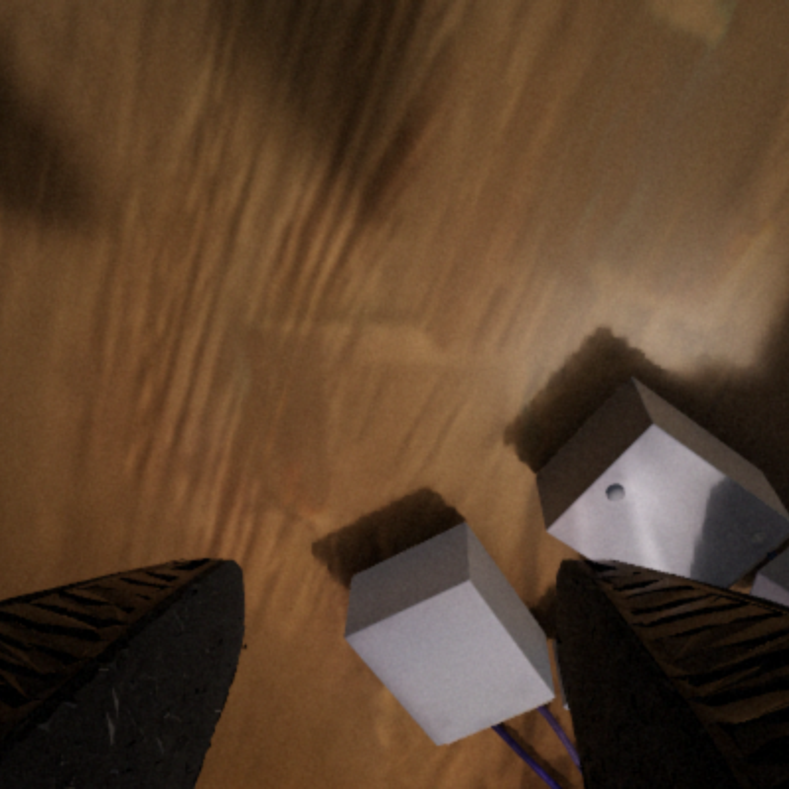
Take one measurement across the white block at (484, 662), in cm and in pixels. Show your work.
Physical span ≈ 2.9 cm
Edges: (410, 715), (538, 624)
Span in pixels = √((538 − 410)² + (715 − 624)²) = 157 px
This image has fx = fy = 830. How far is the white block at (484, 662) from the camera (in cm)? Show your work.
Distance from the camera = focal length × physical span / span in pixels = 830 × 2.9 / 157 = 15.3 cm
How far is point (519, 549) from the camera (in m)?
0.154
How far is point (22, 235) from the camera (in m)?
0.126
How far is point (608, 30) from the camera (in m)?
0.113
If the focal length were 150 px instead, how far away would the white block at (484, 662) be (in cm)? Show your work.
Distance from the camera = focal length × physical span / span in pixels = 150 × 2.9 / 157 = 2.8 cm
